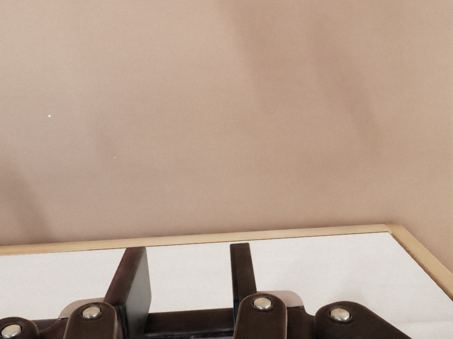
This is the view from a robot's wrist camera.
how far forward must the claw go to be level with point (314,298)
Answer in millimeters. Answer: 56 millimeters.
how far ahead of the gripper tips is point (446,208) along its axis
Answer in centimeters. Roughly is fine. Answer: 15 centimeters.
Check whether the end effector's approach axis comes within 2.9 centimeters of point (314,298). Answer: No.
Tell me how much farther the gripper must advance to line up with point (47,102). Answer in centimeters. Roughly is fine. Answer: 14 centimeters.
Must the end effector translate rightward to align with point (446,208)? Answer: Yes.
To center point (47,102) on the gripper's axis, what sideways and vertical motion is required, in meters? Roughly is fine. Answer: Left by 0.10 meters, up by 0.04 meters.
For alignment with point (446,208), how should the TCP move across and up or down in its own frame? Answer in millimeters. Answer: Right by 162 millimeters, down by 32 millimeters.
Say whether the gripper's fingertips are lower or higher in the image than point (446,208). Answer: Lower.
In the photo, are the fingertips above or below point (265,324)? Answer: Above.
